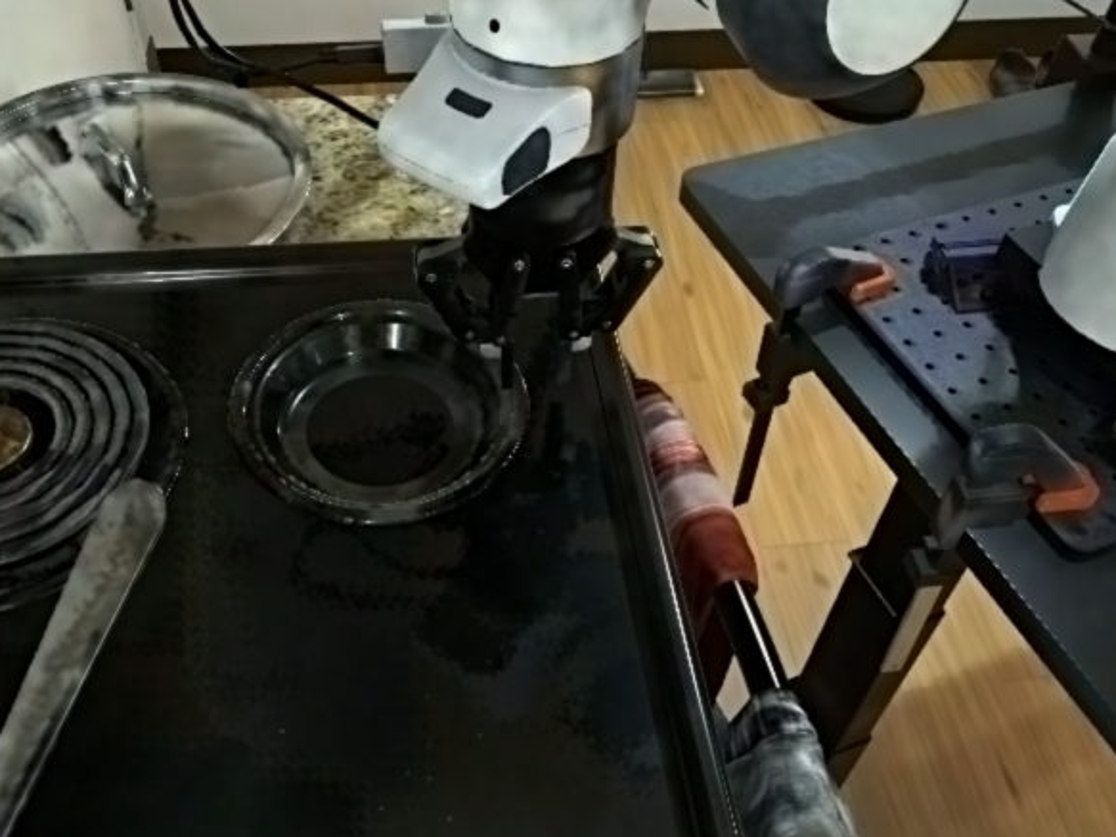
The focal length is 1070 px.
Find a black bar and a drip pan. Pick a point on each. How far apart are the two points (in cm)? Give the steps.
Black bar: pixel (753, 667), depth ≈ 62.7 cm
Drip pan: pixel (364, 336), depth ≈ 71.4 cm
Difference across the image ≈ 31.9 cm
Depth difference = 71.4 − 62.7 = 8.7 cm
Total distance = √(difference across the image² + depth difference²) = √(31.9² + 8.7²) = 33.1 cm
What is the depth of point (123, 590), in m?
0.444
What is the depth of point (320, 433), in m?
0.678
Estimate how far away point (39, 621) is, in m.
0.559
